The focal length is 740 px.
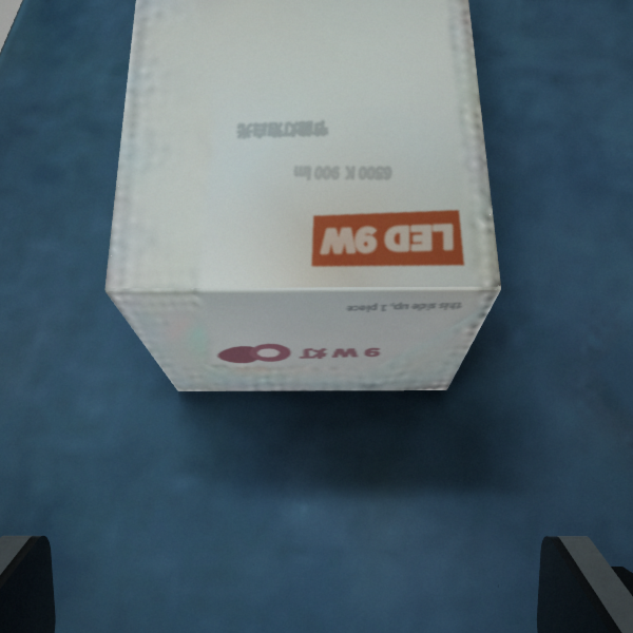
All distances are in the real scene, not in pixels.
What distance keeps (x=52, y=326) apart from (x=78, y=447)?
50mm

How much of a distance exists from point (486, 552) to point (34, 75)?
27.5 centimetres

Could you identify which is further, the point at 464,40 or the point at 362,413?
the point at 362,413

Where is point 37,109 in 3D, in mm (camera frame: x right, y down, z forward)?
(-122, -91, 324)

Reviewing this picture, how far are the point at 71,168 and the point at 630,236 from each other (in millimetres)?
233

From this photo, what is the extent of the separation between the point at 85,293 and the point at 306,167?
0.418 feet

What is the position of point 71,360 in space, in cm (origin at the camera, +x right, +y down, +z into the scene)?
(-9.3, 1.7, 28.2)

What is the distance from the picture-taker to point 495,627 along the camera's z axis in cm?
24.7

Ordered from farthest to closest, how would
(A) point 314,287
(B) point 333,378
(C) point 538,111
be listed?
(C) point 538,111, (B) point 333,378, (A) point 314,287

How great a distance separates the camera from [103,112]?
1.061 ft

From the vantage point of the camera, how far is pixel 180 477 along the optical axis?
0.266m

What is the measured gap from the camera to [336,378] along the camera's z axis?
0.860 ft

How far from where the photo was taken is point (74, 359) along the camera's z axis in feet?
0.926

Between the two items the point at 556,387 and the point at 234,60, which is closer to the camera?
the point at 234,60

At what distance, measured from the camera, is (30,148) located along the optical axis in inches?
12.48

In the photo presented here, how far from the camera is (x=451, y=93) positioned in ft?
0.704

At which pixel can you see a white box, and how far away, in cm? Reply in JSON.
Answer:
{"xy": [367, 168], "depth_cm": 20.6}

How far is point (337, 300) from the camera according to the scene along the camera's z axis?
0.198 metres
